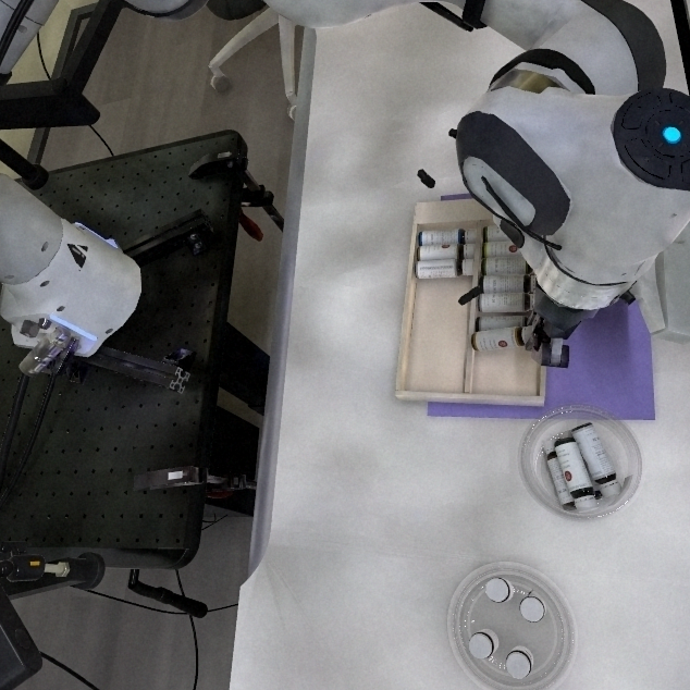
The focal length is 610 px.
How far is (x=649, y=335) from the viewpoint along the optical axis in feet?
2.359

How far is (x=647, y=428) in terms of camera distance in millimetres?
685

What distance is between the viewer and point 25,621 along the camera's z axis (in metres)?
1.661

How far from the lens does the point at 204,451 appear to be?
0.807 meters

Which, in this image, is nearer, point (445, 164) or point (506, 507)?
point (506, 507)

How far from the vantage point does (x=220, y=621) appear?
4.894ft

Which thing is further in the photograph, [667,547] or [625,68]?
[667,547]

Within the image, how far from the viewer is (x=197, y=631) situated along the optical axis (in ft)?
4.924

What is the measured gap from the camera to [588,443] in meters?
0.653

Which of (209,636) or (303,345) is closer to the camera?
(303,345)

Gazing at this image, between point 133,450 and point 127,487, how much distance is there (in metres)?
0.050

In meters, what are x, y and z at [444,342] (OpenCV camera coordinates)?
(0.131, -0.004, 0.797)

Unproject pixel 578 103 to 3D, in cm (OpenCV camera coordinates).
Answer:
(15.6, -16.1, 40.4)

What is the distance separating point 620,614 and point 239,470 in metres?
1.052

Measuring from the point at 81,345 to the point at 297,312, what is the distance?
30.7 centimetres

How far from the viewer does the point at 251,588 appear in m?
0.761

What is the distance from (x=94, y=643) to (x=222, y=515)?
1.581 ft
